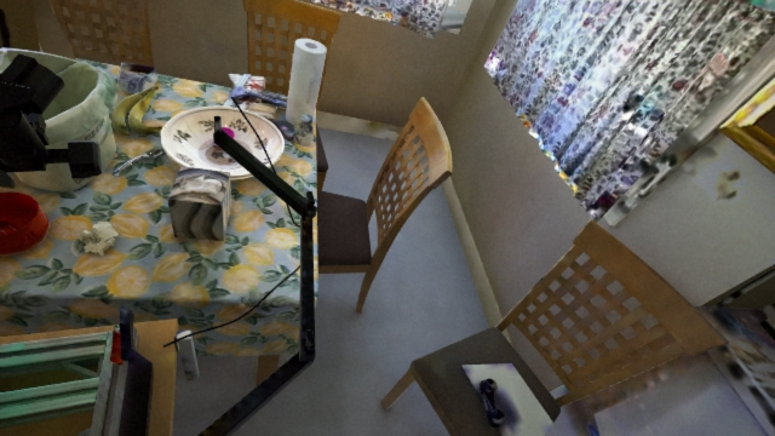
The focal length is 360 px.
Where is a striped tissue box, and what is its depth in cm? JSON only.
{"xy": [190, 213], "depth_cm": 81.6}
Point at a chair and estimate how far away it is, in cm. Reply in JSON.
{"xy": [437, 365], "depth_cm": 117.1}
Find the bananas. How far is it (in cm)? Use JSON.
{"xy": [136, 125], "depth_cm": 104.0}
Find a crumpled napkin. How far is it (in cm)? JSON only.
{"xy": [103, 237], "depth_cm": 77.8}
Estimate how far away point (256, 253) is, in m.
0.903
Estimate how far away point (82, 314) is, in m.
0.759
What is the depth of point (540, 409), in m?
1.158
